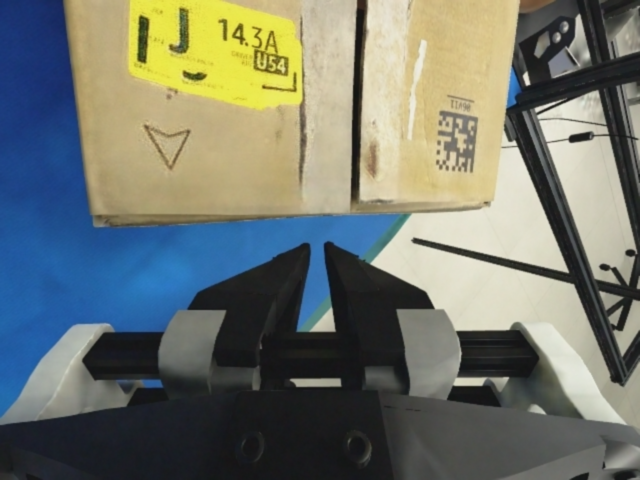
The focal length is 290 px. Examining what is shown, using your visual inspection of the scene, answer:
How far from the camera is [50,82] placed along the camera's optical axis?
0.556 ft

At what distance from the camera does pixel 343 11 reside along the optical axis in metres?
0.12

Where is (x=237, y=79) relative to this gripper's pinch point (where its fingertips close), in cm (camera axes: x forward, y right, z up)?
(-5.3, -3.0, 6.7)

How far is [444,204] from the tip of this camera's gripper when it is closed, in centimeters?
7.9

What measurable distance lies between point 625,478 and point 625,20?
1.676 ft

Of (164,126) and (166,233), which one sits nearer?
(164,126)

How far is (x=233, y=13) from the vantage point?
0.346 ft

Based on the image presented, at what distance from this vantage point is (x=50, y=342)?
7.52 inches

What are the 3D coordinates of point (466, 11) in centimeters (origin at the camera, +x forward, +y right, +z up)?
(14.3, 7.4, 11.5)

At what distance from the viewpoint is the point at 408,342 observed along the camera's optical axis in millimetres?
74

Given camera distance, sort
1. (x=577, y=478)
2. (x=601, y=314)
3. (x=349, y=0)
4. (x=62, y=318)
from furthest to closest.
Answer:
(x=601, y=314) → (x=62, y=318) → (x=349, y=0) → (x=577, y=478)

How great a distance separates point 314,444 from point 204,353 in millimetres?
40

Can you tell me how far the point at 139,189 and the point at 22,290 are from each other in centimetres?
15.5

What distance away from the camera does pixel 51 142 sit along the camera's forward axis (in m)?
0.17

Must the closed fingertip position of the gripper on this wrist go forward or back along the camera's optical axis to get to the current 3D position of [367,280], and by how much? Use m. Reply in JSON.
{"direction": "back", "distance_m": 0.065}

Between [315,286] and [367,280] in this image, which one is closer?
[367,280]

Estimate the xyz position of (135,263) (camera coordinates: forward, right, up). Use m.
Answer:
(0.204, -0.132, -0.017)

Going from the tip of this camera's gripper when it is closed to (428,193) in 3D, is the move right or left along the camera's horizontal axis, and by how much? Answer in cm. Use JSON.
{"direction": "right", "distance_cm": 5.9}

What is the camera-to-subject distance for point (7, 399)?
18.7 centimetres

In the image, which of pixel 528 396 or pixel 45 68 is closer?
pixel 528 396

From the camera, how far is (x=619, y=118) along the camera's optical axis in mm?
410

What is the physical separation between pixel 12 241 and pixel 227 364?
19.5cm

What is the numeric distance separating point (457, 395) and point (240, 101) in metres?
0.14

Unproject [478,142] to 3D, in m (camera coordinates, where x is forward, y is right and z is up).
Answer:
(0.163, 0.090, 0.056)

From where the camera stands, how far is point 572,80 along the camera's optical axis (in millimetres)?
260

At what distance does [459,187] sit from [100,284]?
24.1 cm

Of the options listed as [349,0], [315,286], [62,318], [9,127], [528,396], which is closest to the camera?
[528,396]
